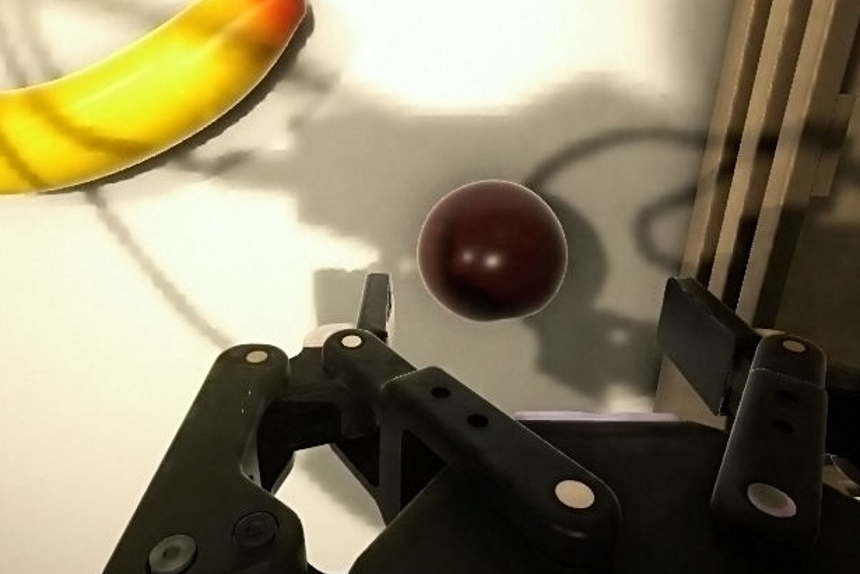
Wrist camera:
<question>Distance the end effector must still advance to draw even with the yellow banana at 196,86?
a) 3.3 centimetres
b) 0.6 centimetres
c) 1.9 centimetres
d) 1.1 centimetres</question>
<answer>a</answer>
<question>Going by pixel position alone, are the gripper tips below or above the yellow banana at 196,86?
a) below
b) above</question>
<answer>a</answer>
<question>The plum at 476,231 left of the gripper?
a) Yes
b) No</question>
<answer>a</answer>
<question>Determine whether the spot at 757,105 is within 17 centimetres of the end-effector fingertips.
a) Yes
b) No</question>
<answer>a</answer>
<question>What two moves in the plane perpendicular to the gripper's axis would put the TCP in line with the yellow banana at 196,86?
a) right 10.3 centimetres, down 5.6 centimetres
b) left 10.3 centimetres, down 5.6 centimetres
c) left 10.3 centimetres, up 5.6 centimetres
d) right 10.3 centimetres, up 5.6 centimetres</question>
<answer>c</answer>
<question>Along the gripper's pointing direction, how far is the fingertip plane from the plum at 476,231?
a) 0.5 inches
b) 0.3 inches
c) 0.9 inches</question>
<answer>c</answer>
